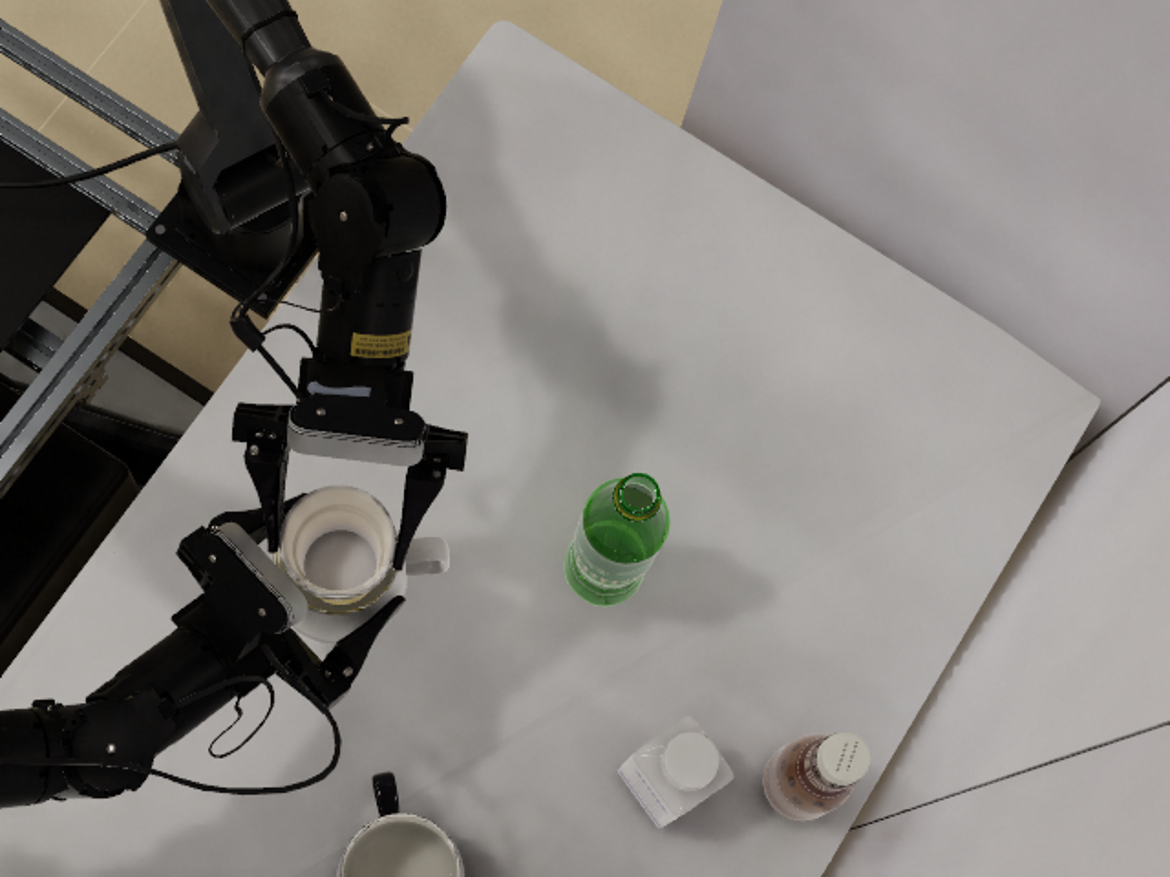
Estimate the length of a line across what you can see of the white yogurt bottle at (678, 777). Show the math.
Physical size ≈ 5.4 cm
Edge pixels: (652, 740), (697, 803)
Apparent size = √((697 - 652)² + (803 - 740)²) = 77 px
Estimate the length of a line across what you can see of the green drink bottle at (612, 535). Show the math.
Physical size ≈ 5.8 cm
Edge pixels: (579, 519), (655, 557)
Apparent size = √((655 - 579)² + (557 - 519)²) = 85 px
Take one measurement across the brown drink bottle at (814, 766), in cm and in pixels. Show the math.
Physical size ≈ 5.7 cm
Edge pixels: (799, 736), (835, 809)
Apparent size = √((835 - 799)² + (809 - 736)²) = 81 px
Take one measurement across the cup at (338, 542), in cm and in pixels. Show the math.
Physical size ≈ 7.3 cm
Edge pixels: (338, 484), (338, 597)
Apparent size = 597 - 484 = 113 px
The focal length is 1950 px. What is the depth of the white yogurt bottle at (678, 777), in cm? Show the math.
Distance = focal length × physical size / apparent size = 1950 × 5.4 / 77 = 136.8 cm
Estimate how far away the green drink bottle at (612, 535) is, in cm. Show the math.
Distance = focal length × physical size / apparent size = 1950 × 5.8 / 85 = 133.1 cm
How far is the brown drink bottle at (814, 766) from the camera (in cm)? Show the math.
Distance = focal length × physical size / apparent size = 1950 × 5.7 / 81 = 137.2 cm
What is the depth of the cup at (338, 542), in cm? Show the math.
Distance = focal length × physical size / apparent size = 1950 × 7.3 / 113 = 126.0 cm
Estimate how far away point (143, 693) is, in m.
1.175
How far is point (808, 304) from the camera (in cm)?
158.9
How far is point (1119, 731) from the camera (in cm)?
100.1
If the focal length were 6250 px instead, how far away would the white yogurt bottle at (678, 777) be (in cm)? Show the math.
Distance = focal length × physical size / apparent size = 6250 × 5.4 / 77 = 438.3 cm
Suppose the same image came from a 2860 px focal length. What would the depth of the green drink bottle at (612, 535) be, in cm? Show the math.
Distance = focal length × physical size / apparent size = 2860 × 5.8 / 85 = 195.2 cm
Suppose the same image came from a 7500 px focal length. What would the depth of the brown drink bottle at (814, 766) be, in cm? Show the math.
Distance = focal length × physical size / apparent size = 7500 × 5.7 / 81 = 527.8 cm
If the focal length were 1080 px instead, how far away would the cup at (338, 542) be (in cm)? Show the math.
Distance = focal length × physical size / apparent size = 1080 × 7.3 / 113 = 69.8 cm
